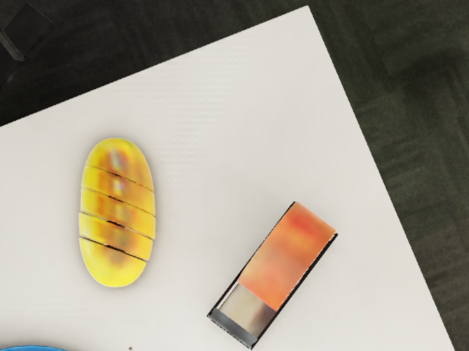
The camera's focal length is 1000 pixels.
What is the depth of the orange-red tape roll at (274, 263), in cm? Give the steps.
Physical size: about 14.6 cm
Edges: (228, 333), (316, 216)
Size in pixels = sqrt((316 - 228)^2 + (333 - 216)^2) = 146 px
Depth = focal length * physical size / size in pixels = 1000 * 14.6 / 146 = 100.0 cm
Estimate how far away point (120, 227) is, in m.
1.022
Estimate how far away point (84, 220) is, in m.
1.029
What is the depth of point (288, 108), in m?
1.073
